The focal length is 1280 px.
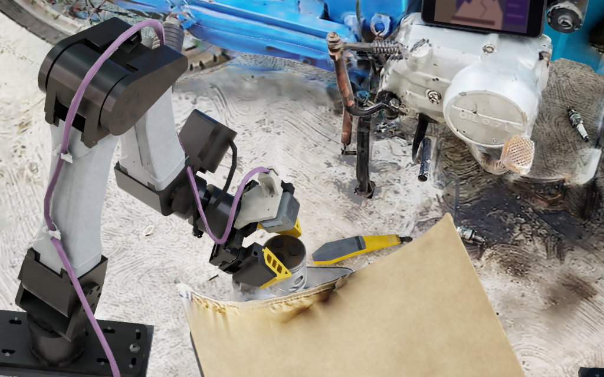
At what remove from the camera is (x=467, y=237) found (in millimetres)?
1816

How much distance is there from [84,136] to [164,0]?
45.4 centimetres

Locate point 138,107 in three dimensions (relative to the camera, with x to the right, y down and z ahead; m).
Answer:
(-0.162, -0.080, 1.268)

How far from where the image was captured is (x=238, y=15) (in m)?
1.656

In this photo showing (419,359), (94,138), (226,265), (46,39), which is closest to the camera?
(94,138)

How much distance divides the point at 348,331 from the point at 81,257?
304 millimetres

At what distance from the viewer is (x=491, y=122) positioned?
1.573m

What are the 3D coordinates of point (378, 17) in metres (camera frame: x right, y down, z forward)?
(0.096, -0.215, 1.606)

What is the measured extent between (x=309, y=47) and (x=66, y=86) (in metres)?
0.483

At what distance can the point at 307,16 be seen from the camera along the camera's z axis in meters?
1.653

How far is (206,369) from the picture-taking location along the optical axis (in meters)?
1.296

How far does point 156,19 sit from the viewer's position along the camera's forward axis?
1.702 m

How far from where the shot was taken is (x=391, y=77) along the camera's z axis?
5.256ft

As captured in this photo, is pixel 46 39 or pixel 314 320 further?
pixel 46 39

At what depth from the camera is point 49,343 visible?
144.0cm

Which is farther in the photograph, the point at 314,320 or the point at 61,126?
the point at 314,320

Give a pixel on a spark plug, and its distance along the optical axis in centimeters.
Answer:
[578,122], 196.2 centimeters

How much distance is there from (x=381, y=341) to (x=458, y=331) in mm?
89
